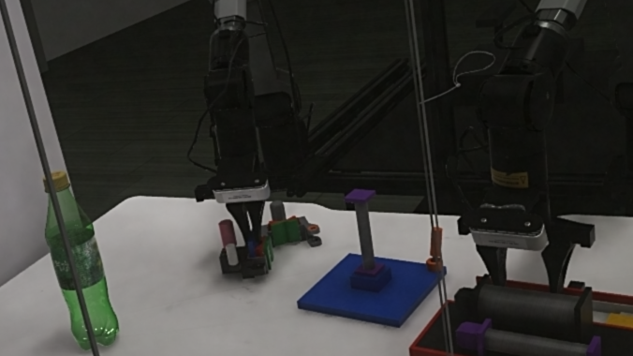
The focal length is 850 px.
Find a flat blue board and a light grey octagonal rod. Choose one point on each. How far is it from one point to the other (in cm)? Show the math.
Flat blue board: at (379, 295), depth ≈ 109.0 cm
Light grey octagonal rod: at (235, 262), depth ≈ 121.6 cm
Gap in the image plane ≈ 18.2 cm
Depth gap = 121.6 - 109.0 = 12.6 cm
Total distance = √(gap in the image plane² + depth gap²) = √(18.2² + 12.6²) = 22.1 cm
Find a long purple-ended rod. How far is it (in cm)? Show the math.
Location: (364, 198)
Edges: (359, 189), (369, 276)
Apparent size = √((369 - 359)² + (276 - 189)²) = 88 px
True size ≈ 11.5 cm
Depth = focal length · true size / apparent size = 850 · 11.5 / 88 = 111.1 cm
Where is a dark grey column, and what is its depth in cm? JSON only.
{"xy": [528, 313], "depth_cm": 87.8}
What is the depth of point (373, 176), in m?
1.56
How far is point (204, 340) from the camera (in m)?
1.10
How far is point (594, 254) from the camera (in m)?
1.11
